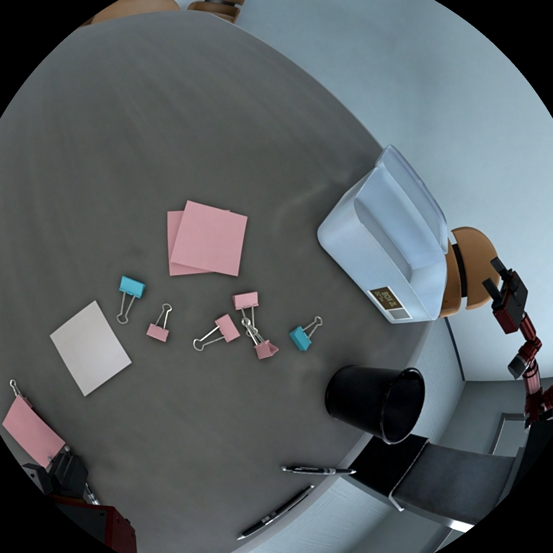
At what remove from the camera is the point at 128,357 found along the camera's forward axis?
6.69 inches

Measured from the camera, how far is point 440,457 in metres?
0.246

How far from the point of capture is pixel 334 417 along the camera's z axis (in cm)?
24.1

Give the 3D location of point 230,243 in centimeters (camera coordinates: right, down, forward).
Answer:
(-5.2, -3.7, 24.0)

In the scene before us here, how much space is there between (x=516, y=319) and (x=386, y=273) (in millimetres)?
452

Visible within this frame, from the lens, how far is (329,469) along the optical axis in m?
0.219

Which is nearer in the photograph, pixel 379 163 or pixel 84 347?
pixel 84 347

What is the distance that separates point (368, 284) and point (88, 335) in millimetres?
347

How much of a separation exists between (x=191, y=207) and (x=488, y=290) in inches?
24.92

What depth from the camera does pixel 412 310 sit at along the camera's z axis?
269 mm

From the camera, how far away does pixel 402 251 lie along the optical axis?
381 millimetres

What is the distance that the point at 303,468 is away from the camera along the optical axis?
20.2 cm

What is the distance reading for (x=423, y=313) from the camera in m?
0.257

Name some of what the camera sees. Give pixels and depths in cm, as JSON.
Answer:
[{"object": "black pen holder", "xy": [356, 401], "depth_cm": 20.0}, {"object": "plastic box", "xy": [373, 225], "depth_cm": 36.0}, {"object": "pink binder clip", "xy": [239, 299], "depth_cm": 22.5}, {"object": "white sticky note", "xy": [98, 358], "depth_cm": 15.6}]

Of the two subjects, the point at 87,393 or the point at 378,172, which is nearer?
the point at 87,393

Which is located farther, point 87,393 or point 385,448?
point 385,448

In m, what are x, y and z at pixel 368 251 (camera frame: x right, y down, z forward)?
(0.111, -0.030, 0.247)

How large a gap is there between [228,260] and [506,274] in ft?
2.185
